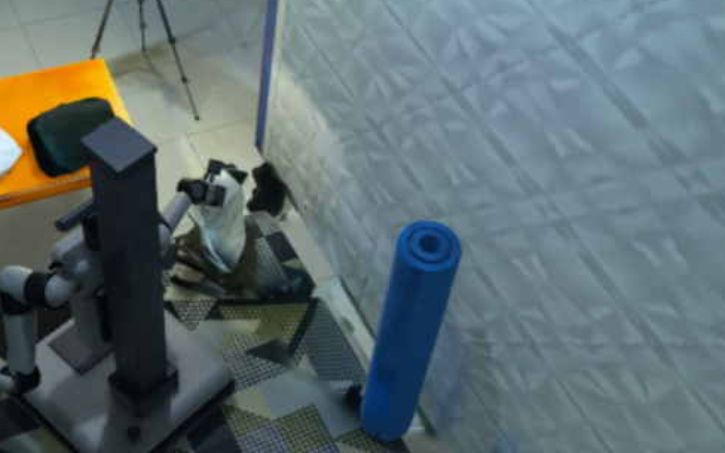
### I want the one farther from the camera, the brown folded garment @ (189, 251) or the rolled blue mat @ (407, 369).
Of the brown folded garment @ (189, 251) and the rolled blue mat @ (407, 369), the more distant from the viewpoint is the brown folded garment.

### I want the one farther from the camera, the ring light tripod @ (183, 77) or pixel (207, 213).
Of the ring light tripod @ (183, 77) and pixel (207, 213), the more distant from the viewpoint is the ring light tripod @ (183, 77).

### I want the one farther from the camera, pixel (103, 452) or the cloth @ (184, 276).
Of pixel (103, 452) and the cloth @ (184, 276), the more distant from the viewpoint is the cloth @ (184, 276).

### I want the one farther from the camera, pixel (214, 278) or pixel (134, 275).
Of pixel (214, 278) and pixel (134, 275), the more distant from the viewpoint is pixel (214, 278).

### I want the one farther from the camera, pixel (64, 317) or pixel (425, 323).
Of pixel (64, 317) and pixel (425, 323), the more distant from the viewpoint is pixel (64, 317).

